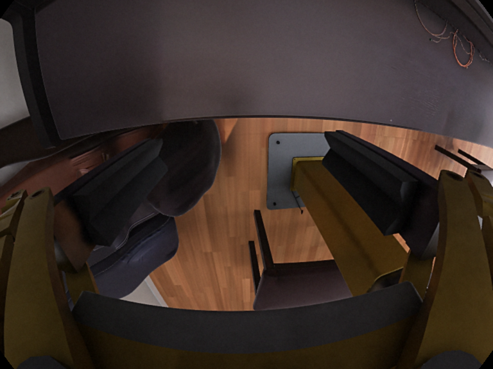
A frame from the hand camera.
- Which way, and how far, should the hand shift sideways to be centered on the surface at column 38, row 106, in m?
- Just about 0.257 m to the left.
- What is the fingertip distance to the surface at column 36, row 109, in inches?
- About 10.7 in straight-line.
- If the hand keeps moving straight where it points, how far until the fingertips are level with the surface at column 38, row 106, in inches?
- The surface at column 38, row 106: 1.9 in.
